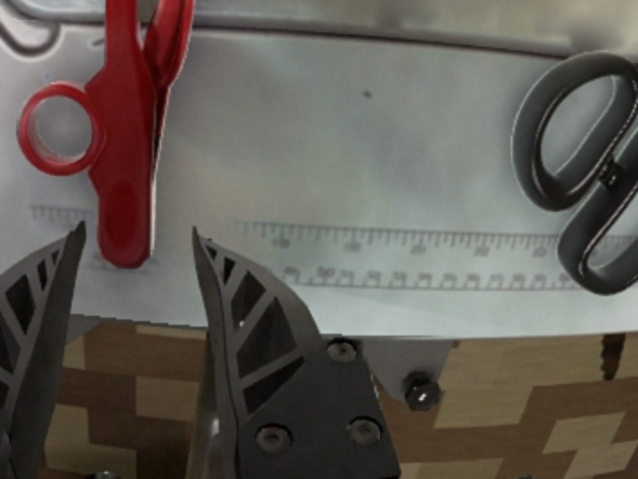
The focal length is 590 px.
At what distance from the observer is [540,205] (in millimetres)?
200

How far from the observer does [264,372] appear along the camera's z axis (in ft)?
0.370

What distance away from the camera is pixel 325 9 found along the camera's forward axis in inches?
6.91

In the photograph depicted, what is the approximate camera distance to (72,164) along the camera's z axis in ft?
0.571

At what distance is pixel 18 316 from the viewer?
12.5 cm

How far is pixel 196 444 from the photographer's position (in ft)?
1.152

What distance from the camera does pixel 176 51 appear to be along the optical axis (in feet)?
0.537

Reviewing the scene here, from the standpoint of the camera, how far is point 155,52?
0.166 metres
